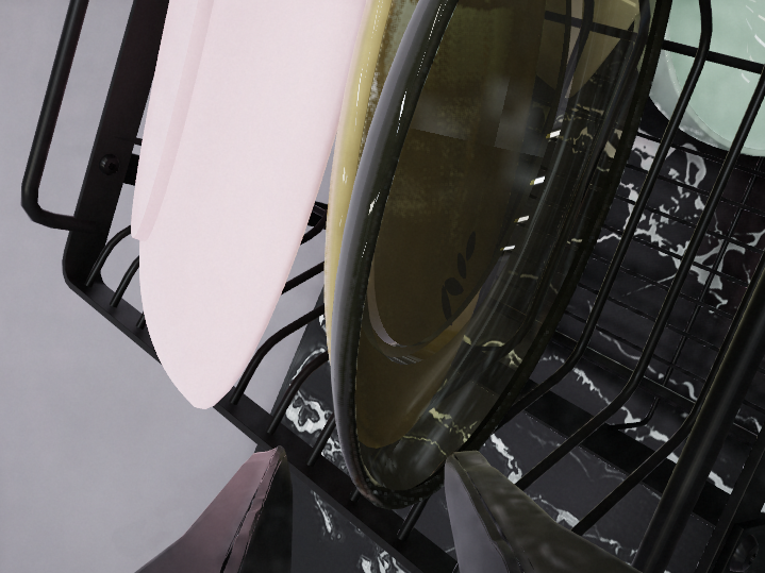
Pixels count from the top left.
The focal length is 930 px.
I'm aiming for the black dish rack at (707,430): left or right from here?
right
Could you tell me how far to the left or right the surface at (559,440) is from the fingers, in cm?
right: 11 centimetres
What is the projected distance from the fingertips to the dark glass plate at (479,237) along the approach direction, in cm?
8 centimetres
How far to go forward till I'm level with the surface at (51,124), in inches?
8 inches
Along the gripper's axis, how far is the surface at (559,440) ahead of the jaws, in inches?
8 inches
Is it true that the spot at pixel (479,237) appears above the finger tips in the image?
yes
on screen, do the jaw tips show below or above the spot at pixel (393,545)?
above
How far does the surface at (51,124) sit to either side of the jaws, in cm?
left: 10 centimetres
